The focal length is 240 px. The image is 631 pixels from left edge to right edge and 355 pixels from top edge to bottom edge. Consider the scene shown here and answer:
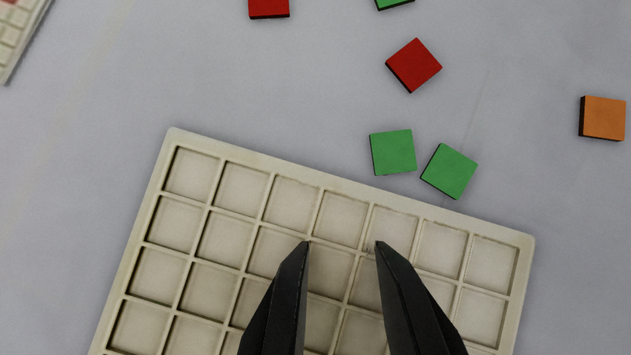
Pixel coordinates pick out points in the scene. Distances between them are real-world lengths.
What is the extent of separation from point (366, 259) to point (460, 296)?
0.056 metres

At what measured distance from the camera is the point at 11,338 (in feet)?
0.465

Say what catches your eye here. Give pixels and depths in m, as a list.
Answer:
- orange tile (606, 114): 0.137 m
- green tile (398, 153): 0.139 m
- red tile (407, 67): 0.143 m

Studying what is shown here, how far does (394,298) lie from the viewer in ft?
0.255

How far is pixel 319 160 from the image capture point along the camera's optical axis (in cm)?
14.4

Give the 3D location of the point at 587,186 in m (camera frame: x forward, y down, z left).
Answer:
(0.138, 0.005, -0.162)

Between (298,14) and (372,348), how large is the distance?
19.9cm

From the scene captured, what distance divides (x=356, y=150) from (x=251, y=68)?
0.266ft

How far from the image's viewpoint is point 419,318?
6.6 cm

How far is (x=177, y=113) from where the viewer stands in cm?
14.9

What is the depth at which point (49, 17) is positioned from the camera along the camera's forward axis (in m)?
0.156

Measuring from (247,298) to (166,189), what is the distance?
7.6 centimetres

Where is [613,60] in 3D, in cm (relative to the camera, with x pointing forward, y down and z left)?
(14.3, -7.2, -18.6)

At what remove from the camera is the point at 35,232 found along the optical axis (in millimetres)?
146

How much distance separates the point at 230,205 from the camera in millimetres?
140
